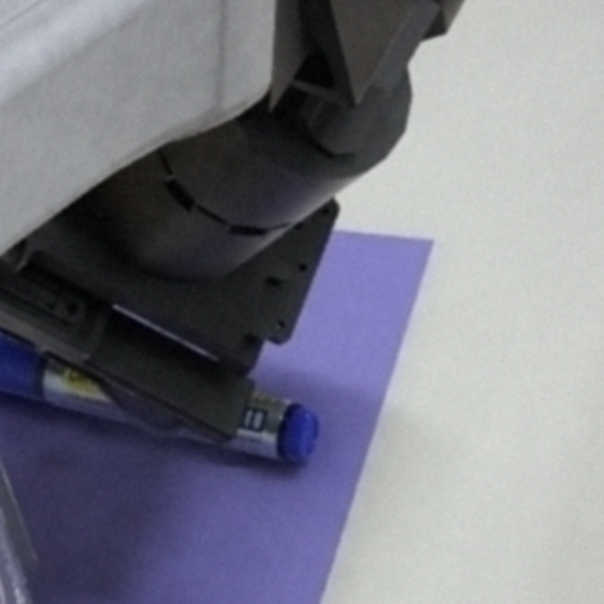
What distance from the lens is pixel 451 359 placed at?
1.401 metres

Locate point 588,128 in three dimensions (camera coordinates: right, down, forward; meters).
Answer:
(0.096, -0.058, 1.461)

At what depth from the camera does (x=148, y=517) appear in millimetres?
1371

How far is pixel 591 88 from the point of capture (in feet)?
4.833

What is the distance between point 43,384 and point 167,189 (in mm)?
189

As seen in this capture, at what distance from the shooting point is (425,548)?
135.0 centimetres

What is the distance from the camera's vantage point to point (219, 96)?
1097 millimetres

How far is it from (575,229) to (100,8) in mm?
413

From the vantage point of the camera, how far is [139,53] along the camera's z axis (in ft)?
3.487

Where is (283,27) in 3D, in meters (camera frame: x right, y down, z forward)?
(-0.005, -0.070, 1.115)

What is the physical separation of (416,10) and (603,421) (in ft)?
0.726

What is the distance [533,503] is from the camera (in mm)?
1357

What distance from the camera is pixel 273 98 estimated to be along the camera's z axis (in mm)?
1120

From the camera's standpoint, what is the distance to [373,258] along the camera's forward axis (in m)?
1.431

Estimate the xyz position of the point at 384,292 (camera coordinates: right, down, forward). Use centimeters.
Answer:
(2.7, -0.3, 142.1)
